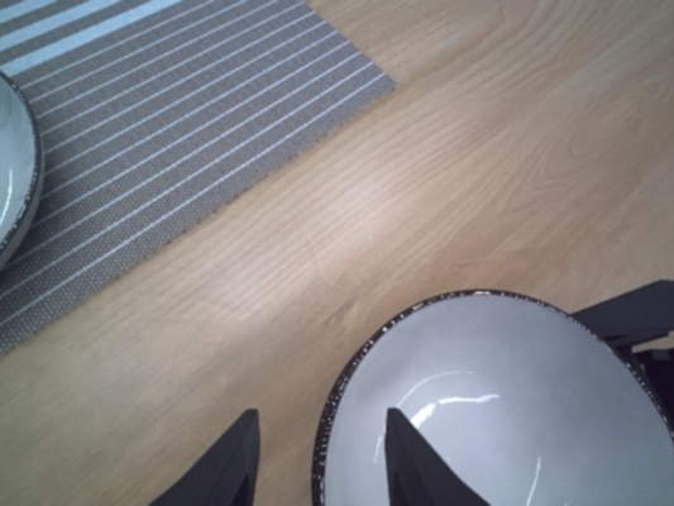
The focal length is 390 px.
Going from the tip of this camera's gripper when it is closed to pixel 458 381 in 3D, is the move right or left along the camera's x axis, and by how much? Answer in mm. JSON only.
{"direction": "right", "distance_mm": 57}

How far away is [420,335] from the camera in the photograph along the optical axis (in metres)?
0.154

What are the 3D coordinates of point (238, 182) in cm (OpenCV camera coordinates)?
(-5.9, -4.2, 23.2)

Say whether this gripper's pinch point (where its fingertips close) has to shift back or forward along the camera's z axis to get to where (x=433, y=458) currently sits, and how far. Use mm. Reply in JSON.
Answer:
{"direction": "back", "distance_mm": 29}

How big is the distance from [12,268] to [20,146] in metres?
0.067

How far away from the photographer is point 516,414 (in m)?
0.163

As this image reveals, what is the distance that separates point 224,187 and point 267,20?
0.473ft

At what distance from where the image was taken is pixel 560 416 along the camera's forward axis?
0.154m

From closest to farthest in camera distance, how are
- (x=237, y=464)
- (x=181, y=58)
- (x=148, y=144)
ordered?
1. (x=237, y=464)
2. (x=148, y=144)
3. (x=181, y=58)

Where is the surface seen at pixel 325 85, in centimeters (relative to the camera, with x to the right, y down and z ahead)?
(-0.8, -11.7, 26.8)

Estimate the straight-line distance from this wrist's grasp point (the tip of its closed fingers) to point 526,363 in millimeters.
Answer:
98

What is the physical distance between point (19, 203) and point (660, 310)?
301 millimetres

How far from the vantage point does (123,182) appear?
8.83 inches

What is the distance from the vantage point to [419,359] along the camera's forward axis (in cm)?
16.3

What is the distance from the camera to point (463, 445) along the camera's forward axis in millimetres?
161

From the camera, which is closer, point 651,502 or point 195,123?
point 651,502

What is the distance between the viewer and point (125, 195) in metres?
0.222

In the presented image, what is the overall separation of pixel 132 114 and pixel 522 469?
0.925 feet

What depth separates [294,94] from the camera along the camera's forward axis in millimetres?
262

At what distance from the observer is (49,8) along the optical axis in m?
0.267

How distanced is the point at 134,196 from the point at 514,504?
0.238 meters

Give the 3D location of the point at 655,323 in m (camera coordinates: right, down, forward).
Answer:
(0.126, 0.028, 0.150)

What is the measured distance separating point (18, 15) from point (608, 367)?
388mm

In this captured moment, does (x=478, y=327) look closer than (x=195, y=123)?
Yes

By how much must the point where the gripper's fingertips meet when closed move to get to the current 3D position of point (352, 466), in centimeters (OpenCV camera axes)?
(0.9, 3.3, 4.0)

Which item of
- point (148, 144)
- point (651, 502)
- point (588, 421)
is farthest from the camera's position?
point (148, 144)

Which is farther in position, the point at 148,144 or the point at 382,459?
the point at 148,144
